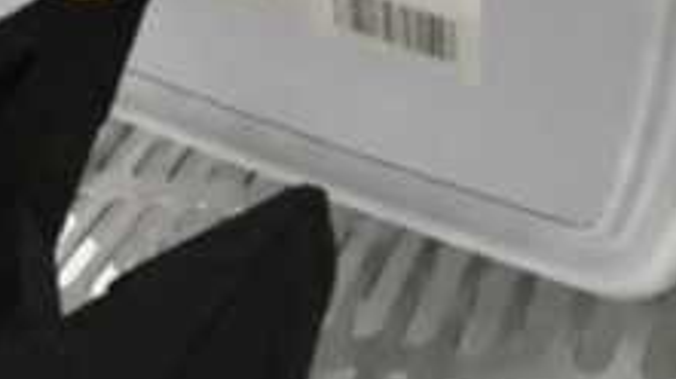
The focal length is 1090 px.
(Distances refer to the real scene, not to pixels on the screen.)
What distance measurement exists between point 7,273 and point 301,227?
0.09 metres

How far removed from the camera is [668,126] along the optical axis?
0.18 meters

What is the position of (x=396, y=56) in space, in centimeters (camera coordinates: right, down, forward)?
(1.1, -2.5, 20.2)

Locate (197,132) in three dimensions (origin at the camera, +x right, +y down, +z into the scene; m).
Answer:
(-0.032, -0.013, 0.258)

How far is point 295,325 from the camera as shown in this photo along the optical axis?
0.12m

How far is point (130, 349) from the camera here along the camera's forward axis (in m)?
0.09

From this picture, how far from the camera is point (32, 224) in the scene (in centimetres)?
20.3

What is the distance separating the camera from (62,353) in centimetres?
9.1

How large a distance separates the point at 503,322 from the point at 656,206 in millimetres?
60

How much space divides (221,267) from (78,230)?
0.802 feet

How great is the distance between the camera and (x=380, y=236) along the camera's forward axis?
0.28 meters

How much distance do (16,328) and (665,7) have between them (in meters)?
0.12

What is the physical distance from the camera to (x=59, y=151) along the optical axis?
0.679 feet

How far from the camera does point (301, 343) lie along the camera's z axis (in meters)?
0.12

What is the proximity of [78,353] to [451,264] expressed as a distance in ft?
1.07

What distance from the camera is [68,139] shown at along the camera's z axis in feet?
0.69

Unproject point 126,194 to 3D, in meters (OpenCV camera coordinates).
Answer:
(-0.063, 0.001, 0.342)
